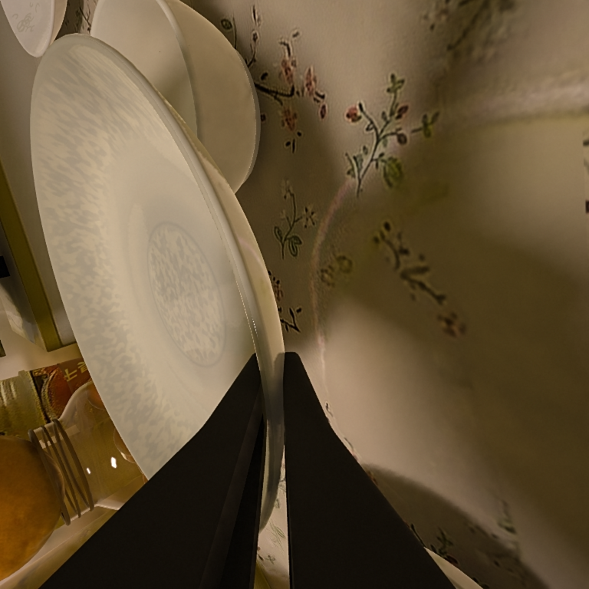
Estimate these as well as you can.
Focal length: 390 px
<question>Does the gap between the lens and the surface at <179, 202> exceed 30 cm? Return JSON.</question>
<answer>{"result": false}</answer>
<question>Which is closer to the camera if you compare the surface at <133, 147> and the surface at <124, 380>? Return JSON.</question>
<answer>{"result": "surface at <133, 147>"}</answer>
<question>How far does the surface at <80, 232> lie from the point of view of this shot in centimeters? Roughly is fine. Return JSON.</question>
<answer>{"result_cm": 19}</answer>
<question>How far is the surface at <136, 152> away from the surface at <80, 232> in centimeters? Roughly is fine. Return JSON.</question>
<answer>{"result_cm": 7}</answer>
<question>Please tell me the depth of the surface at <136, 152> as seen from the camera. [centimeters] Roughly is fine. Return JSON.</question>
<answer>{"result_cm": 14}</answer>
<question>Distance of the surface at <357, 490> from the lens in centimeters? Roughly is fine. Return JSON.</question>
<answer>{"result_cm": 5}</answer>
